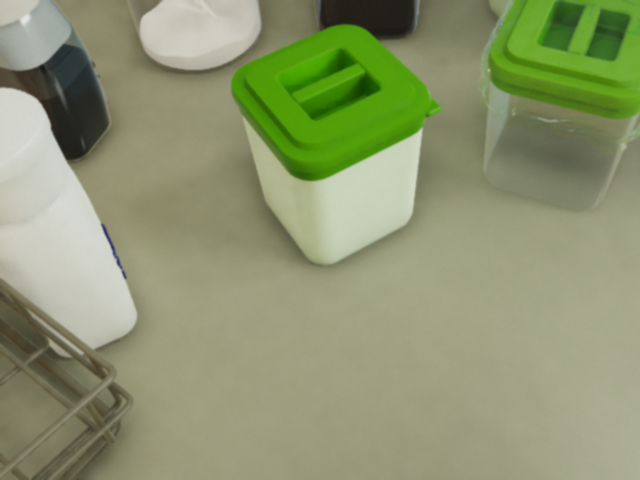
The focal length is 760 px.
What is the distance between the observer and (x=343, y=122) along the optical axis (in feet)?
1.027

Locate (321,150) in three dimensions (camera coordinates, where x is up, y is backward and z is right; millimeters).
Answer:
(36, -308, 1)

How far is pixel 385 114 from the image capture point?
0.316m

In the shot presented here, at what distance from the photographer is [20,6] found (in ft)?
1.177

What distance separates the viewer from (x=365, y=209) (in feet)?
1.154

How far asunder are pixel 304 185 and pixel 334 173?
0.014 meters

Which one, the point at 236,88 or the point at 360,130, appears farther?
the point at 236,88

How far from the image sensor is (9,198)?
10.84 inches

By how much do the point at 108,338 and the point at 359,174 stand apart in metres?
0.138

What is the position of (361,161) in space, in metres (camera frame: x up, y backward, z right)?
(0.033, -0.323, 0.018)

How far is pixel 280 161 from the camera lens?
0.323 meters

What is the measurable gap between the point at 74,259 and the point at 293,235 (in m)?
0.111

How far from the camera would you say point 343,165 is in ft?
1.040

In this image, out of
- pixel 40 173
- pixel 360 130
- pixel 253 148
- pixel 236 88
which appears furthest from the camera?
pixel 253 148

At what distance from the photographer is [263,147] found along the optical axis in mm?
340

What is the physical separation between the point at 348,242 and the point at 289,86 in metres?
0.078

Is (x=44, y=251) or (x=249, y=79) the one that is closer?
(x=44, y=251)
